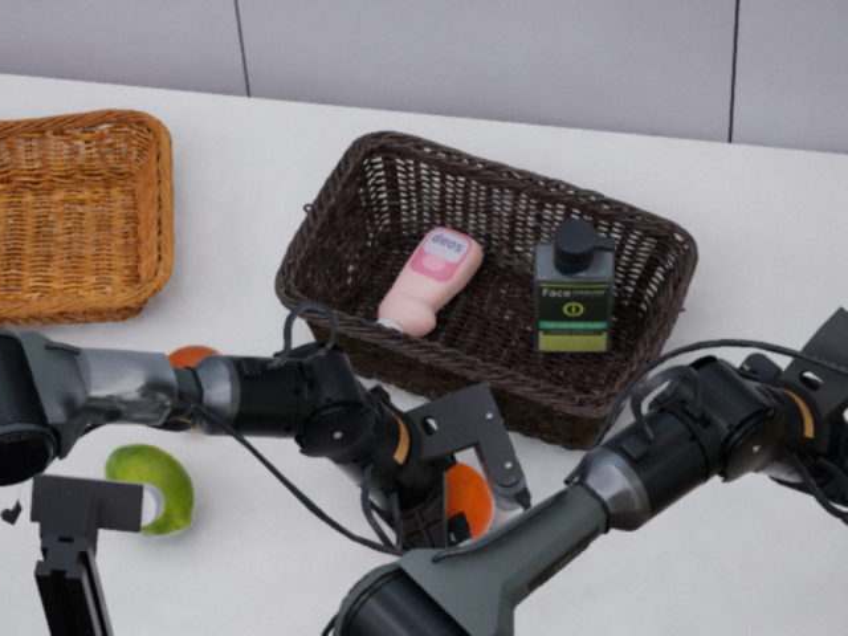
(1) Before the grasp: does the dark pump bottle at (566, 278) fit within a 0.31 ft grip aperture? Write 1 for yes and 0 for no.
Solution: 1
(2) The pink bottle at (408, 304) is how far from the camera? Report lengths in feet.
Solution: about 9.2 ft
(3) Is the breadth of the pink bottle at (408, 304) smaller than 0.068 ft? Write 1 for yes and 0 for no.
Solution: 0
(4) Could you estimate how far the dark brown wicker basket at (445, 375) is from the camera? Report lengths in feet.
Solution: about 9.0 ft
